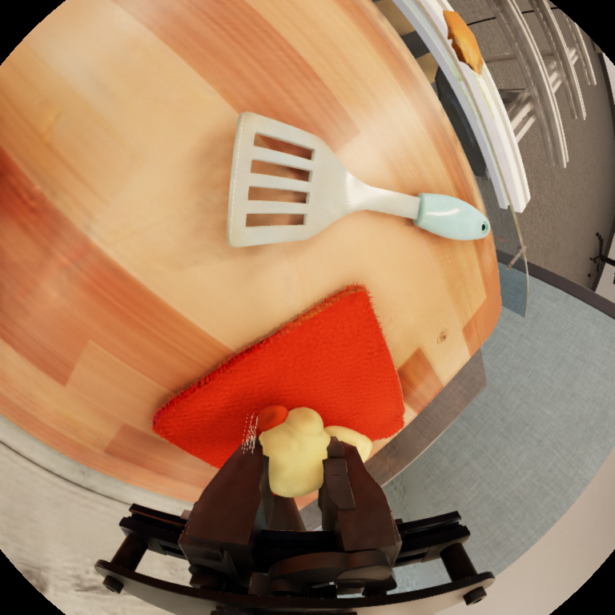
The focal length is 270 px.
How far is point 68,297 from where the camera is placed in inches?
2.52

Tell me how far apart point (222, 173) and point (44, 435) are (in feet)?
0.467

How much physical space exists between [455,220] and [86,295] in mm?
141

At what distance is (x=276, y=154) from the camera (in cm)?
6.1

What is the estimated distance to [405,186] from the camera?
9.5 cm

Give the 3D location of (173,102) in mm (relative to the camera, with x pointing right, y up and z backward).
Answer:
(-39, 59, -55)

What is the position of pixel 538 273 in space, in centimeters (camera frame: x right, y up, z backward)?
(26.4, 3.9, -22.7)

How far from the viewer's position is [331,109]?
7.3 cm

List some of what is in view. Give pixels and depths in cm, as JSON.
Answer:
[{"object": "slotted spatula", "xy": [440, 212], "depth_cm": 9.5}, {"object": "yellow toy", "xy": [284, 432], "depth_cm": 8.1}]

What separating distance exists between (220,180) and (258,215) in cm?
1.6

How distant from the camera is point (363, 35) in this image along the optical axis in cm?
6.2

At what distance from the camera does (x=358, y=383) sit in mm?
121

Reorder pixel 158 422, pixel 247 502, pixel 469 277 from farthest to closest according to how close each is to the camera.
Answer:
pixel 469 277, pixel 158 422, pixel 247 502

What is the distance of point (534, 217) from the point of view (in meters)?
1.042

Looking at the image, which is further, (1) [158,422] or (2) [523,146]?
(2) [523,146]

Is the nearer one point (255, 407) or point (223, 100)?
point (223, 100)

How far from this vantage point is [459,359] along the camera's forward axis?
166mm

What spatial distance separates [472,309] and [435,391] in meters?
0.063
